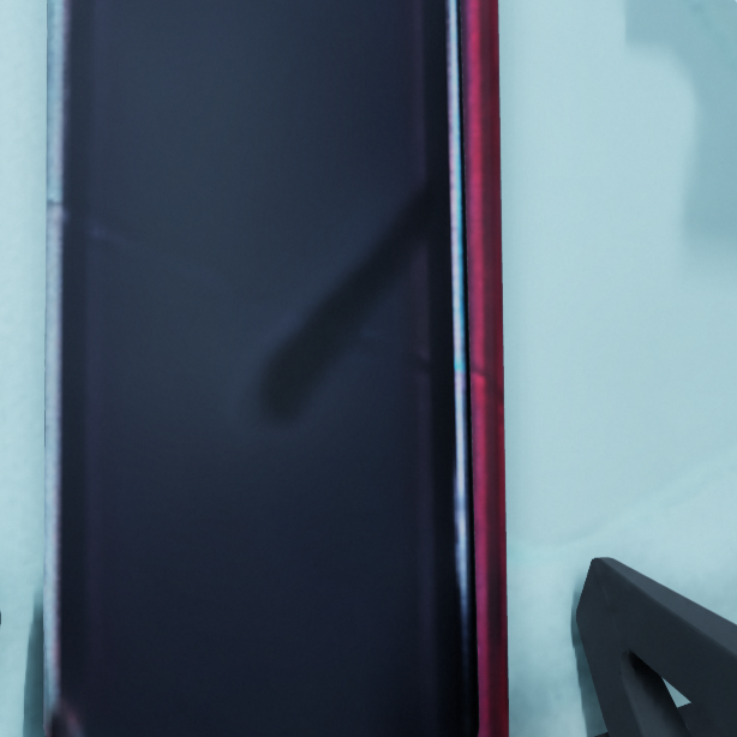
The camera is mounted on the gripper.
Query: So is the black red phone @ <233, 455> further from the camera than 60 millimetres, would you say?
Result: Yes
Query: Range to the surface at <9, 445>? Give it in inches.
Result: 4.8 inches
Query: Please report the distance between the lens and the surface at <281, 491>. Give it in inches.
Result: 4.5 inches
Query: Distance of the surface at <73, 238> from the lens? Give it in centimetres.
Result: 11.8 centimetres
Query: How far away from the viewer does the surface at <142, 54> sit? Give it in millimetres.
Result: 125 millimetres
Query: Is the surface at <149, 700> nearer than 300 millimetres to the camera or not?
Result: Yes
